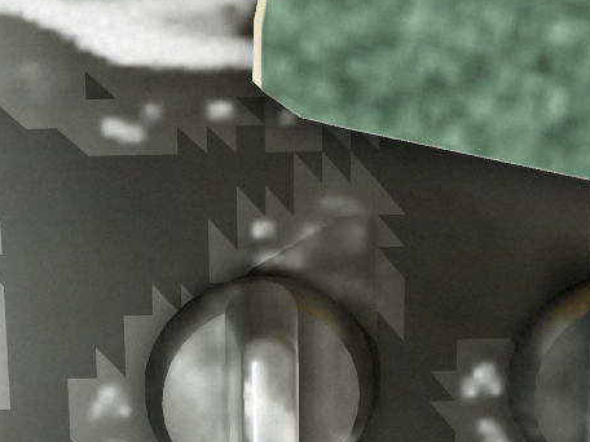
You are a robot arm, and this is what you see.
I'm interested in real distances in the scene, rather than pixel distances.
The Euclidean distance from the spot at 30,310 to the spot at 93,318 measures 1 cm.
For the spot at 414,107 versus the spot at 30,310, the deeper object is the spot at 30,310.
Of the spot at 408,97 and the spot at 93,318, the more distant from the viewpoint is the spot at 93,318.
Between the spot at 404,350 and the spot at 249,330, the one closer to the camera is the spot at 249,330.
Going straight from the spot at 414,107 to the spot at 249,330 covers 4 cm.
